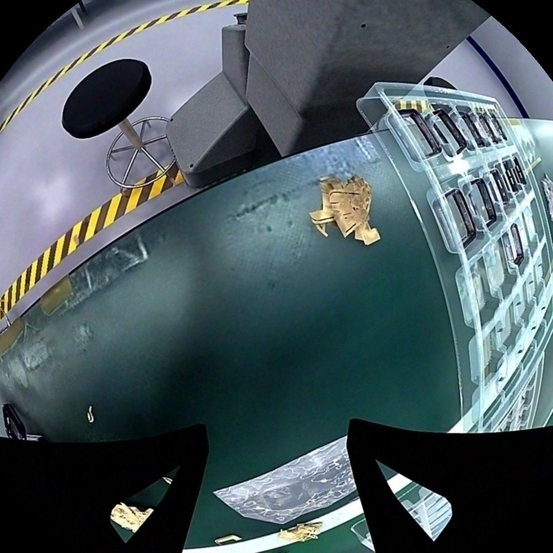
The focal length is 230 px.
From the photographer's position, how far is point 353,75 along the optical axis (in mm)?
159

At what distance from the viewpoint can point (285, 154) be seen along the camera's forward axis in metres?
0.32

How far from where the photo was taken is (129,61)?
1.224ft

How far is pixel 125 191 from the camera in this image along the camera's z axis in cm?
82.9

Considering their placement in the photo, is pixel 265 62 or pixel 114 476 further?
pixel 265 62

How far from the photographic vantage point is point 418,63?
0.475ft

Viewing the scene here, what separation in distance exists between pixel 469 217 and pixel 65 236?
134.1 centimetres

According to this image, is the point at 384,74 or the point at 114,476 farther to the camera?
the point at 384,74

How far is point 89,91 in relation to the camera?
357mm

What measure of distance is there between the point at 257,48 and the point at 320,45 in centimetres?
12.5

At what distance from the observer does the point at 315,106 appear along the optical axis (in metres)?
0.20

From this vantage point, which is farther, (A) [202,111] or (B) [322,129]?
(A) [202,111]

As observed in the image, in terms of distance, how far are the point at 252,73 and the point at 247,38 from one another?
0.07m

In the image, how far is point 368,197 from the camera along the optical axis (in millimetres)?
145

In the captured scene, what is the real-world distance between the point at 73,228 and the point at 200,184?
0.75m

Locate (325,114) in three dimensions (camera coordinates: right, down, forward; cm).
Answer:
(5.8, -19.2, 22.6)

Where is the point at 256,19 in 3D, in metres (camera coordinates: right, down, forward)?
(-0.022, -0.282, 0.142)
